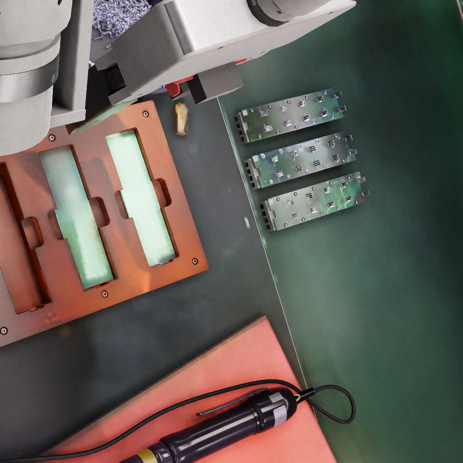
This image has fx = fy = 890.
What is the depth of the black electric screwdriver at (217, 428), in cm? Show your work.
True size ≈ 4.8 cm
Edge pixels: (209, 408), (226, 447)
Size in the image = √((226 − 209)² + (447 − 408)²) = 43 px
Depth = focal length × true size / size in the image = 890 × 4.8 / 43 = 99.3 cm
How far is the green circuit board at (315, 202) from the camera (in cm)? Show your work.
True size ≈ 4.2 cm
Edge pixels: (310, 186), (320, 216)
Size in the image = √((320 − 310)² + (216 − 186)²) = 32 px
Depth = focal length × true size / size in the image = 890 × 4.2 / 32 = 116.8 cm
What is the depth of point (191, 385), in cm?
105.5
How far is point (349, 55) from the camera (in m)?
1.266
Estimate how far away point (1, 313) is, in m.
0.933
